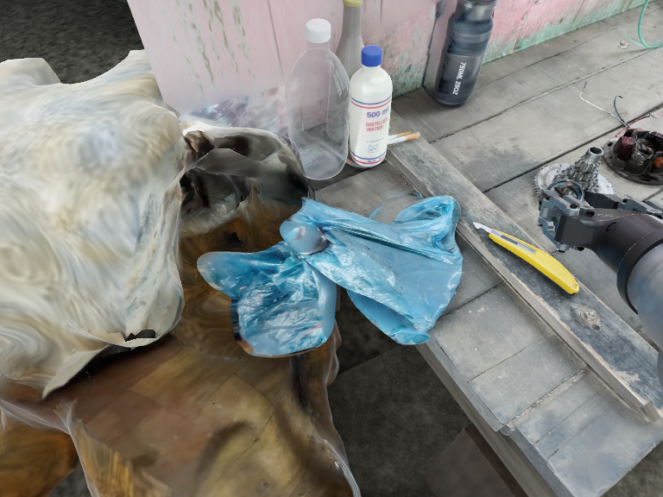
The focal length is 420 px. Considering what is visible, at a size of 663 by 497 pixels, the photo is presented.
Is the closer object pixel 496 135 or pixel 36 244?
pixel 36 244

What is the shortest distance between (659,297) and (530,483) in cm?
32.9

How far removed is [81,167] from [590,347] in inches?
24.30

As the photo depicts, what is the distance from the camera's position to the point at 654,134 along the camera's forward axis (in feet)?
2.319

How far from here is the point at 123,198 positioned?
0.488 m

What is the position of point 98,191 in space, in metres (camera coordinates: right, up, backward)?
(-0.260, 0.063, -0.470)

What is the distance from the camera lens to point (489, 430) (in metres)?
0.499

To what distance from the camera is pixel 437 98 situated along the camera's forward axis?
831 millimetres

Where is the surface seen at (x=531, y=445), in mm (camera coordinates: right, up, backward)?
(213, -210, -447)

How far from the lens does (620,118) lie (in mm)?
787

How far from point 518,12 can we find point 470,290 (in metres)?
0.636

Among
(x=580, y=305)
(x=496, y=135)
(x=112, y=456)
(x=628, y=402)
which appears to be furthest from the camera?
(x=496, y=135)

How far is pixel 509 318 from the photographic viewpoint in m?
0.538

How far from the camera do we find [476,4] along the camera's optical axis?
670mm

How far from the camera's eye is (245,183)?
793mm

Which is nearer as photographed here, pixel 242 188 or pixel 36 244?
pixel 36 244

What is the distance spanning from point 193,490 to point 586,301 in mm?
582
